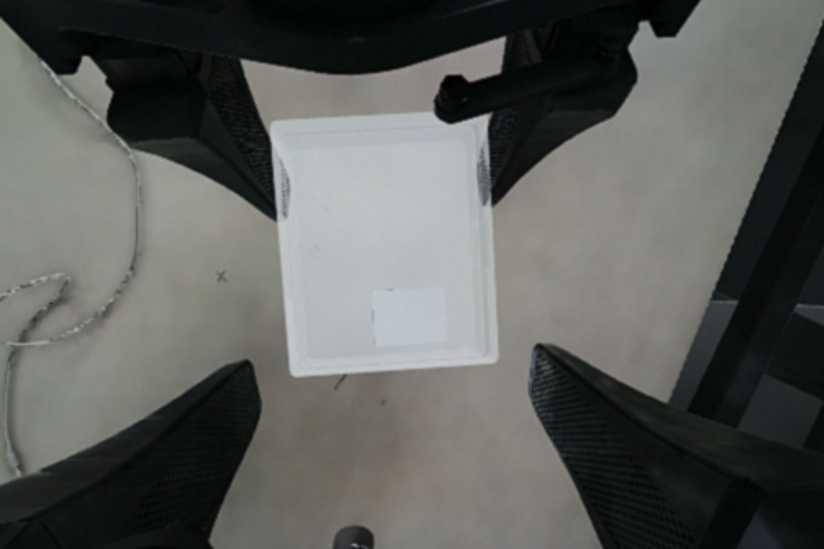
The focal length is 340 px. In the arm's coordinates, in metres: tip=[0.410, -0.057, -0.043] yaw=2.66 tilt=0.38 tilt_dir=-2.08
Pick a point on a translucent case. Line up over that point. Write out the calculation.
Translucent case: at (371, 192)
Going straight down, the gripper lands at: (392, 359)
Offset right in the picture ≈ -0.004 m
Offset up in the picture ≈ 0.071 m
Picture right, in the arm's axes = (cos(yaw), sin(yaw)) = (cos(2.66), sin(2.66)) = (-0.886, 0.463)
Picture up, in the arm's axes = (-sin(yaw), cos(yaw)) = (-0.463, -0.886)
Move = offset right × picture right + offset up × picture up = -0.004 × (-0.886, 0.463) + 0.071 × (-0.463, -0.886) = (-0.029, -0.065) m
Goal = tip + move = (0.410, -0.057) + (-0.029, -0.065) = (0.381, -0.122) m
Distance to move = √((-0.029)² + (-0.065)²) = 0.071 m
Lined up before the move (within 0.02 m)? 0.071 ≥ 0.02, so no
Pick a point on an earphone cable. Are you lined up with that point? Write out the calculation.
Earphone cable: at (11, 456)
Going straight down, the gripper lands at: (392, 359)
Offset right in the picture ≈ -0.252 m
Offset up in the picture ≈ -0.065 m
Picture right, in the arm's axes = (cos(yaw), sin(yaw)) = (cos(2.66), sin(2.66)) = (-0.886, 0.463)
Picture up, in the arm's axes = (-sin(yaw), cos(yaw)) = (-0.463, -0.886)
Move = offset right × picture right + offset up × picture up = -0.252 × (-0.886, 0.463) + (-0.065) × (-0.463, -0.886) = (0.253, -0.059) m
Goal = tip + move = (0.410, -0.057) + (0.253, -0.059) = (0.663, -0.116) m
Distance to move = √(0.253² + (-0.059)²) = 0.260 m
Lined up (within 0.02 m)? 0.260 ≥ 0.02, so no
